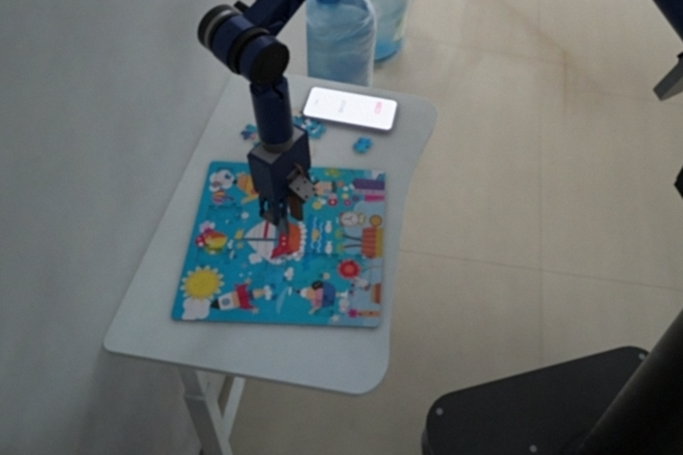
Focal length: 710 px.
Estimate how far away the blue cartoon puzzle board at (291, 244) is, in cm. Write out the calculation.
Actual size ≈ 30.3 cm
Opposite edges: (189, 240), (382, 248)
Apparent size = √((382 − 189)² + (248 − 240)²) = 193 px
Distance from the camera = focal length × actual size ÷ apparent size = 710 × 30.3 ÷ 193 = 111.5 cm
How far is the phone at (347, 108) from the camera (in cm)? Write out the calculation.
Actual size ≈ 17.0 cm
Opposite edges: (306, 102), (395, 117)
Apparent size = √((395 − 306)² + (117 − 102)²) = 90 px
Distance from the camera = focal length × actual size ÷ apparent size = 710 × 17.0 ÷ 90 = 134.1 cm
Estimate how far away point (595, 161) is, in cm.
239.6
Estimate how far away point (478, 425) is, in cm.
137.4
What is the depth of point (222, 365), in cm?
100.2
